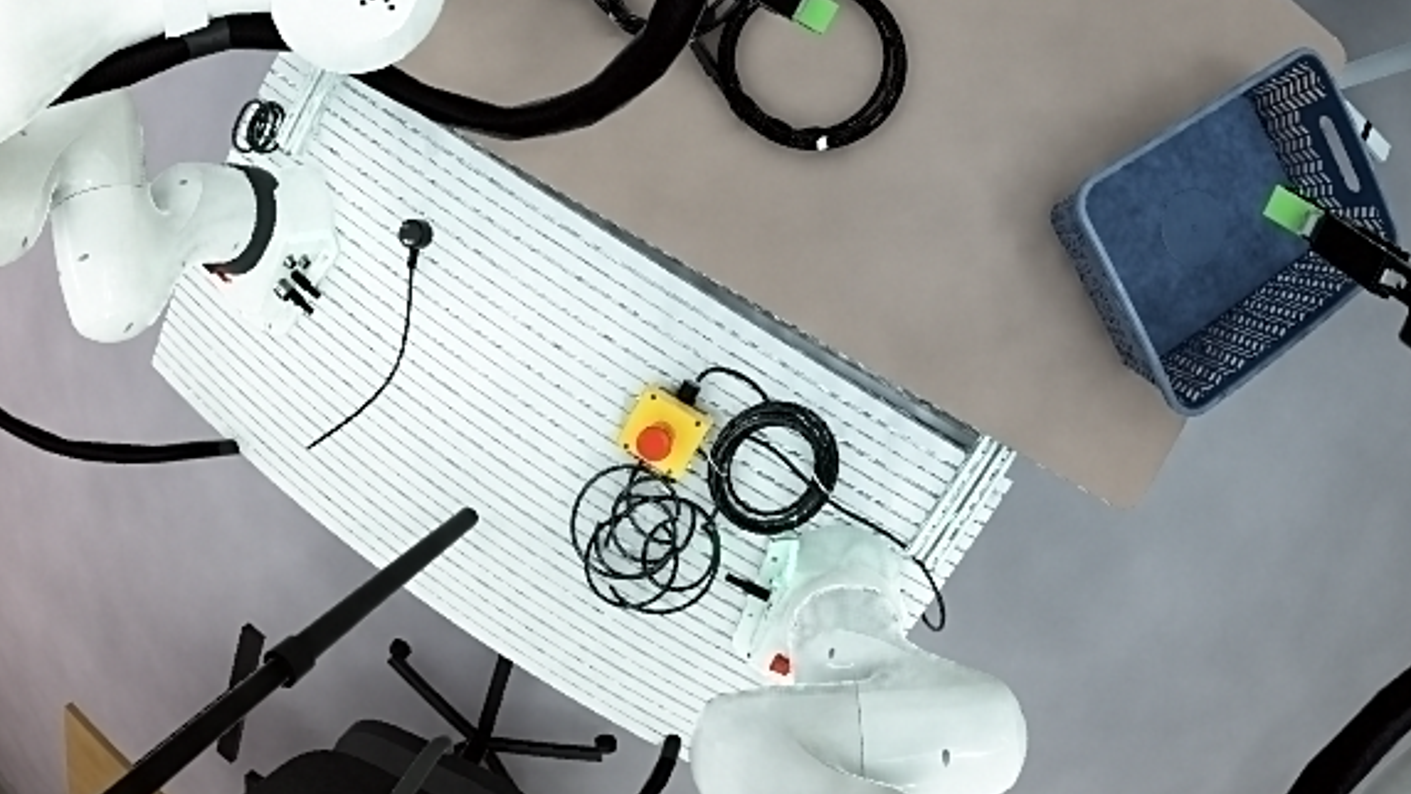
will need to grip the emergency stop button located at (657, 435), how wide is it

0.080 metres

Say how far the blue plastic basket located at (1148, 265) is from the emergency stop button located at (657, 435).

0.514 metres

Work out how far the blue plastic basket located at (1148, 265) is from the camera's viewpoint.

0.687 metres

